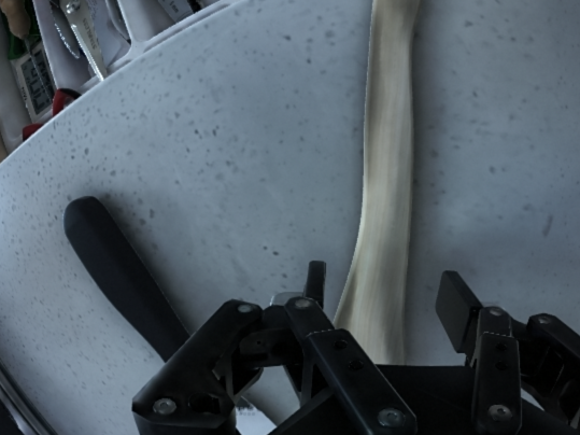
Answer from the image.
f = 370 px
<question>Which is at less depth: the ice pick at (17,23) or the spot at (390,151)?</question>
<answer>The spot at (390,151)</answer>
<question>closer one? the spot at (533,96) / the black handled knife at (84,234)</question>
<answer>The spot at (533,96)</answer>
<question>Is it the spot at (477,43) or the spot at (339,350) that's farther from the camera?</question>
<answer>The spot at (477,43)</answer>
<question>Quick check: how far is the ice pick at (17,23) from the black handled knife at (84,234) in mm?</question>
<answer>~295 millimeters</answer>
<question>Estimate the distance from the camera to the wooden utensil at (378,272). In mm, please.</question>
<answer>~177 millimeters</answer>
<question>Please report the distance between the lens and the spot at (566,214). In mm, please.</question>
<answer>~163 millimeters</answer>
